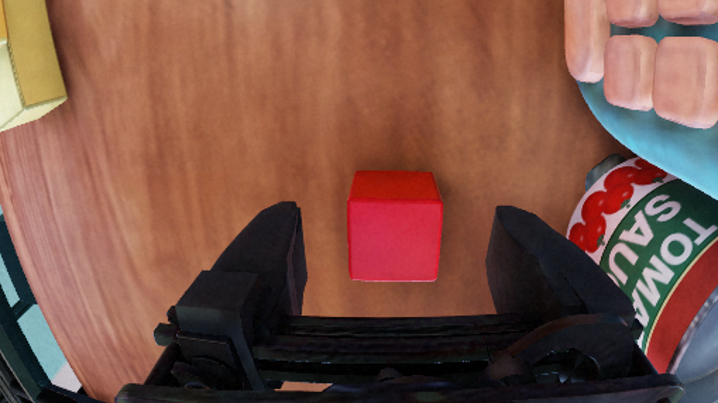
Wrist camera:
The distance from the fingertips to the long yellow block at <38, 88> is one hundred fifty-nine millimetres.
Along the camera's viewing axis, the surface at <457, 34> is one hundred twenty-four millimetres out.
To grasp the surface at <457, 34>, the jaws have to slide right.
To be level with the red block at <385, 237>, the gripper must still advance nine millimetres.
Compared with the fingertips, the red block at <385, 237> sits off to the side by three millimetres left.
